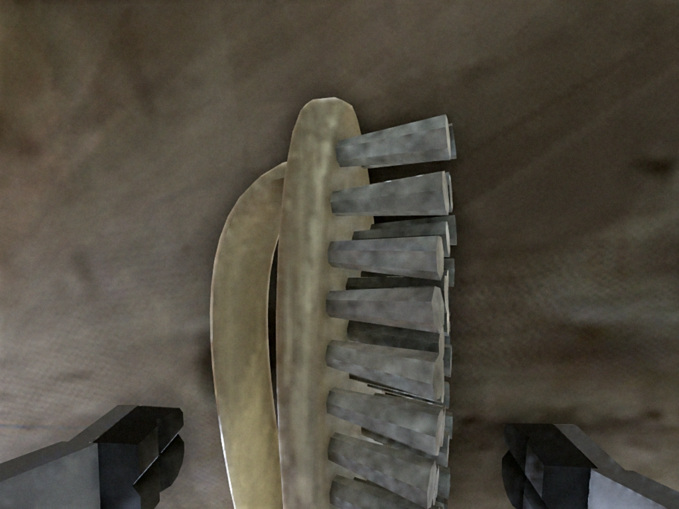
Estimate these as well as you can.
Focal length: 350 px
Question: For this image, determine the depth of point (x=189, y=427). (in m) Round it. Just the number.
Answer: 0.10

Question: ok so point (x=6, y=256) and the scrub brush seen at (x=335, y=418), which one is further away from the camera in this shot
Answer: point (x=6, y=256)

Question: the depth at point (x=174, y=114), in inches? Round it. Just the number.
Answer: 3

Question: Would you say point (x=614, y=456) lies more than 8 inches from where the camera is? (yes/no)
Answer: No.

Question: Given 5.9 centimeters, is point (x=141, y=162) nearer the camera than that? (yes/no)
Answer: No.

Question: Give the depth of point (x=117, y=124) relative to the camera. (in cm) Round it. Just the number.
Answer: 8

